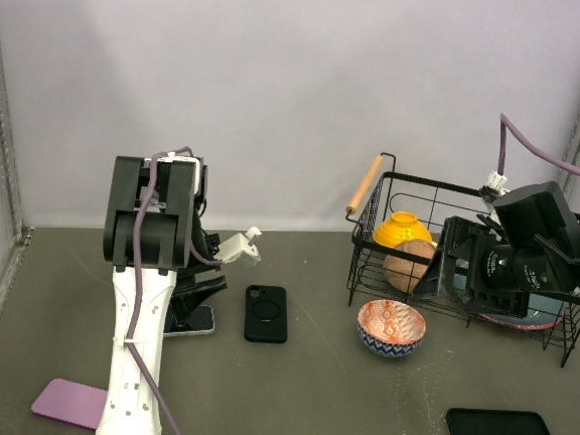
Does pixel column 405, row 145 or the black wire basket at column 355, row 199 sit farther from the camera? pixel column 405, row 145
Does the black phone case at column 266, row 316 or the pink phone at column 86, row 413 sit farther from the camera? black phone case
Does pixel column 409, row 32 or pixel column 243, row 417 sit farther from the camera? pixel column 409, row 32
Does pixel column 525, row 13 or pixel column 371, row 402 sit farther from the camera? pixel column 525, row 13
